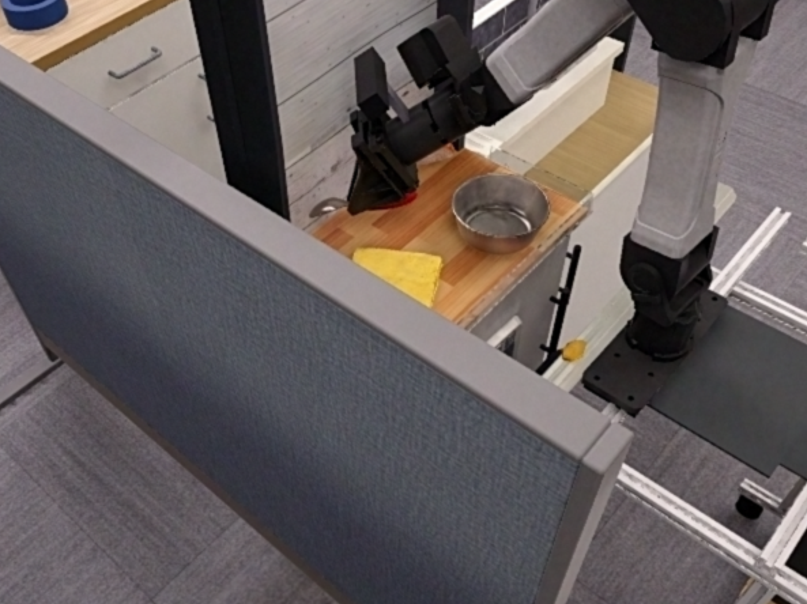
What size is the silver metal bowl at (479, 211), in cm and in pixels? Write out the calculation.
Real size ≈ 11.8 cm
Opposite edges: (454, 214), (549, 214)
Size in pixels = 549 − 454 = 95 px
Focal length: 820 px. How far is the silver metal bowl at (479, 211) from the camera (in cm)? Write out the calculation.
Depth = focal length × real size / size in pixels = 820 × 11.8 / 95 = 101.9 cm
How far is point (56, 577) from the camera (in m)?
1.420
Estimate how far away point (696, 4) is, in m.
0.595
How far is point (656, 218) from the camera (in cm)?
75.8
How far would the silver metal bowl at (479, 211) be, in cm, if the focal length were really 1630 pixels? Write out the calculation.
Depth = focal length × real size / size in pixels = 1630 × 11.8 / 95 = 202.5 cm
